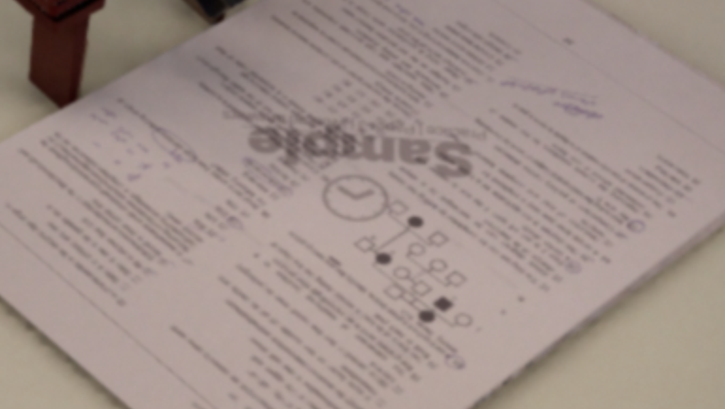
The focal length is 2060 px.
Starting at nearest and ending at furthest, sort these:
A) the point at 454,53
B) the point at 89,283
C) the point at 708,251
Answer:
the point at 89,283 < the point at 708,251 < the point at 454,53

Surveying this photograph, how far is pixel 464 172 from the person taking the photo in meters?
0.803

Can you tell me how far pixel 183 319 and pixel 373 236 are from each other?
0.272 feet

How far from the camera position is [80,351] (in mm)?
720

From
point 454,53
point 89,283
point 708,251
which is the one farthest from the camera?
point 454,53

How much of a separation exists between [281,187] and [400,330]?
8.3cm

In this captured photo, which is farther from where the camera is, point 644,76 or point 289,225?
point 644,76

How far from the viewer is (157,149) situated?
0.797m

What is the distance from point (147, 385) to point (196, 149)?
0.397 ft

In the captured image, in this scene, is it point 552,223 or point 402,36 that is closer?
point 552,223

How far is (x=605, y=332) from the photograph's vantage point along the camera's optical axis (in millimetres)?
758

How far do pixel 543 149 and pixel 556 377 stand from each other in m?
0.114

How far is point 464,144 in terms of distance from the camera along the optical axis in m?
0.815

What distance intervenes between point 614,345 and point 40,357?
0.679 ft

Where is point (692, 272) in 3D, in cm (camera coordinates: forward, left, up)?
(78.5, -12.5, -2.6)

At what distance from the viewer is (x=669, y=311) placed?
2.522ft

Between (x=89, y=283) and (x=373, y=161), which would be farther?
(x=373, y=161)

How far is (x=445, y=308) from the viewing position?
2.459 ft

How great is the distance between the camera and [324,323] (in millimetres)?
739

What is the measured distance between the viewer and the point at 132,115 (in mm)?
810

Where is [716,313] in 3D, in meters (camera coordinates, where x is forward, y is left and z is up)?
(0.770, -0.132, -0.041)

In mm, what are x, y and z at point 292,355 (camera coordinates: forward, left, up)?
(727, 25, -53)

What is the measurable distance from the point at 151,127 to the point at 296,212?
0.071 m
